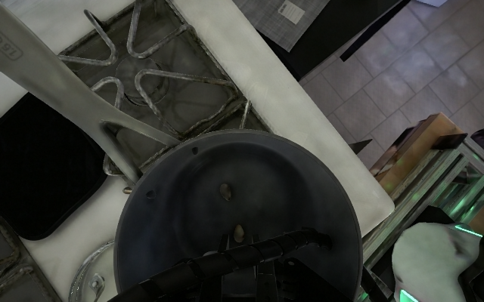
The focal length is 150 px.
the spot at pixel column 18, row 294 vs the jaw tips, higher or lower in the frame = lower
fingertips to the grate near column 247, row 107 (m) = 0.16
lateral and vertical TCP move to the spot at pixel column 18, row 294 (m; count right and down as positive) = (-0.35, 0.12)
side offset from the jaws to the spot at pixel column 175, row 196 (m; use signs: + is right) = -0.08
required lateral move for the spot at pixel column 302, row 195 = right
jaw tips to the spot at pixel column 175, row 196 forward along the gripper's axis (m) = 0.01
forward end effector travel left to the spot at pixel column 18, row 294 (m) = 0.08
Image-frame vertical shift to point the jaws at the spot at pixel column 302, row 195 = up
